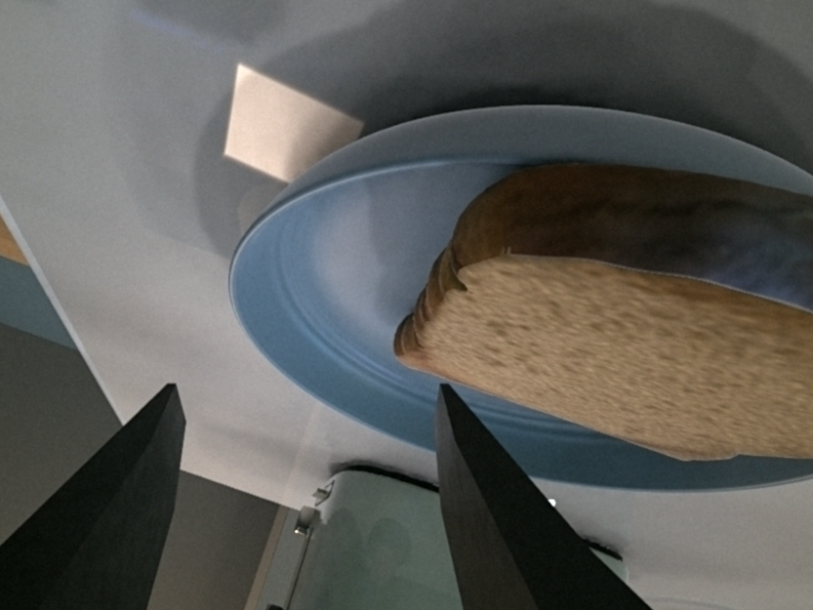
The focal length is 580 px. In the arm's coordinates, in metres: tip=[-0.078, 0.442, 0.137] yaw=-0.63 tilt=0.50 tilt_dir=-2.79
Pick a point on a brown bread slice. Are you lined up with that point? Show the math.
Brown bread slice: at (671, 272)
Spot straight below the gripper: (390, 173)
Error right in the image ≈ 0.052 m
Error up in the image ≈ 0.019 m, ignoring height (the point only appears below the landing spot because of the viewpoint)
Image right, in the arm's axes = (cos(yaw), sin(yaw)) = (cos(-0.63), sin(-0.63)) = (0.808, -0.589)
Image up, in the arm's axes = (-sin(yaw), cos(yaw)) = (0.589, 0.808)
Move = error right × image right + error up × image up = 0.052 × (0.808, -0.589) + 0.019 × (0.589, 0.808) = (0.053, -0.015) m
Target = tip + move = (-0.078, 0.442) + (0.053, -0.015) = (-0.025, 0.427) m
Length of the move = √(0.053² + (-0.015)²) = 0.055 m
Lined up (within 0.02 m)? 0.055 ≥ 0.02, so no
